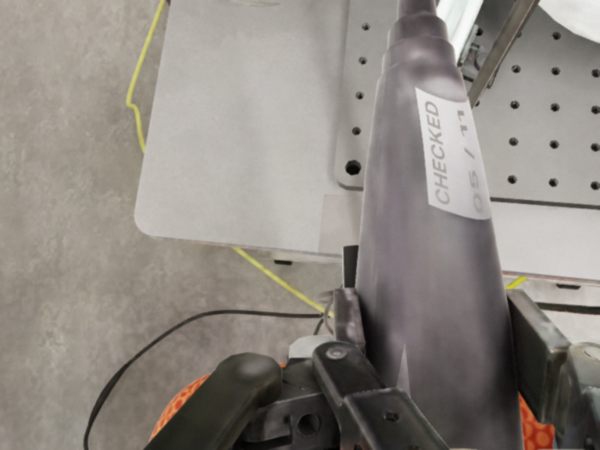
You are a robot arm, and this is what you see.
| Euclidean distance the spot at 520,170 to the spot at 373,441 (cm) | 29.8 |
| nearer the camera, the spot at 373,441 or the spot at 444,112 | spot at 373,441 |
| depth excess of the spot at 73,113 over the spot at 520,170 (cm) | 87.0 |
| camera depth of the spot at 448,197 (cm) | 15.2 |
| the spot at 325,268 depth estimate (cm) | 110.2 |
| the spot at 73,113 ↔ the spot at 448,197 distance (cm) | 122.4 |
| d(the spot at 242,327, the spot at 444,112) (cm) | 97.6 |
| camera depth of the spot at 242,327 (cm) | 109.2 |
